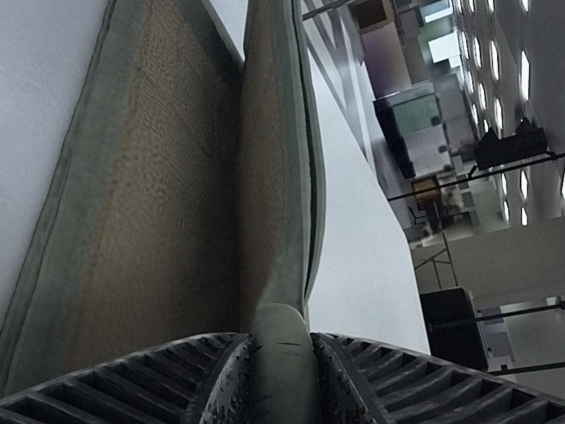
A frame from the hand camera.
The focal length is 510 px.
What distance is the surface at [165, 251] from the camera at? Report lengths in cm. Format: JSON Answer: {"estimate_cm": 15.6}
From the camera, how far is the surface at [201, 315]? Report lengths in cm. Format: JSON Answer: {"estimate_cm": 16.8}
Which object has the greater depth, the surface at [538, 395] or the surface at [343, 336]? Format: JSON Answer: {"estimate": "surface at [343, 336]"}
